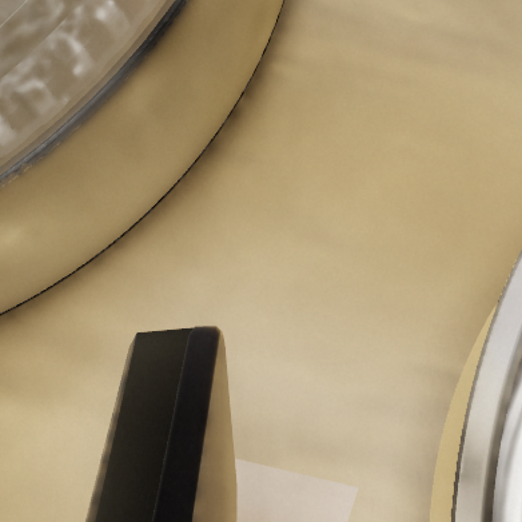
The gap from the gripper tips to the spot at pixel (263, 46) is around 8.1 centimetres.
